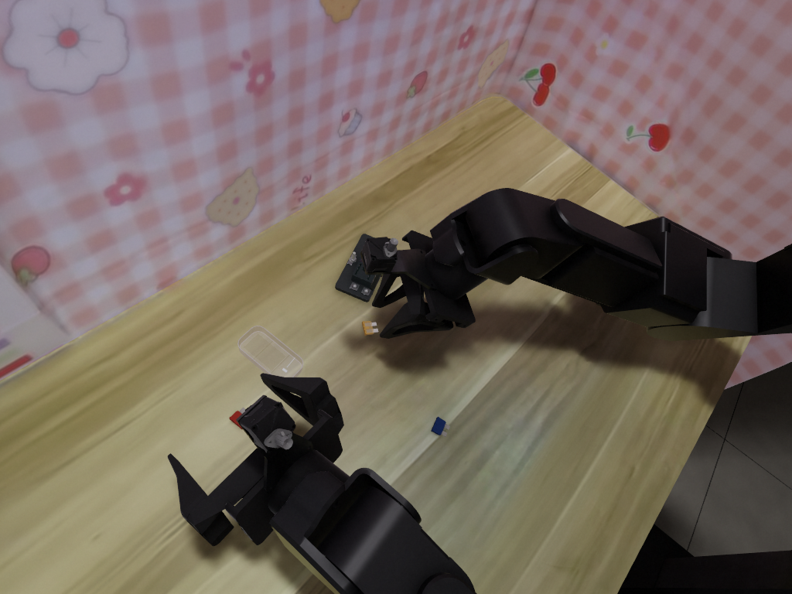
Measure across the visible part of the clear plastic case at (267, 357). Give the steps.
Physical size ≈ 4.0 cm
Opposite edges: (259, 368), (281, 341)
Size in pixels = sqrt((281 - 259)^2 + (368 - 341)^2) = 35 px
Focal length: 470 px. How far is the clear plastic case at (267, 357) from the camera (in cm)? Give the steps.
Distance from the camera = focal length * physical size / size in pixels = 470 * 4.0 / 35 = 53.7 cm
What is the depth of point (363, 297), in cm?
61.1
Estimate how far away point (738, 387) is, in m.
1.611
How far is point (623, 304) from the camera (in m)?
0.535
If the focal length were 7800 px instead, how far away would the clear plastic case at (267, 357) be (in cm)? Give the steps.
Distance from the camera = focal length * physical size / size in pixels = 7800 * 4.0 / 35 = 891.4 cm
